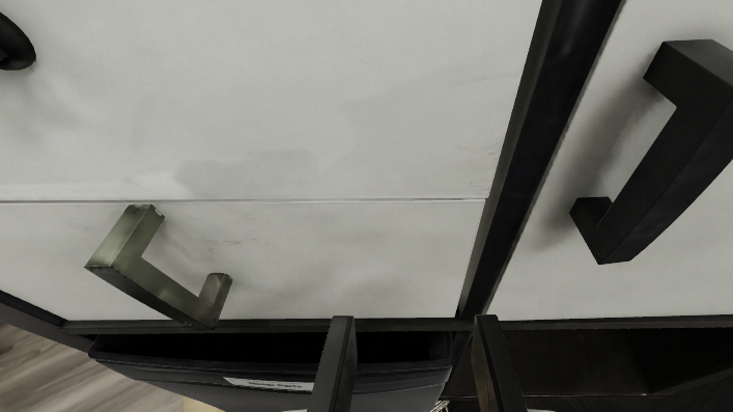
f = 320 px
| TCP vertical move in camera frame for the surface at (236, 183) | up |
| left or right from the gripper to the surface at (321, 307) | left |
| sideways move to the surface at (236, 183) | 0.079 m left |
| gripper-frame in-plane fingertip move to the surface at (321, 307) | 0.072 m left and 0.104 m down |
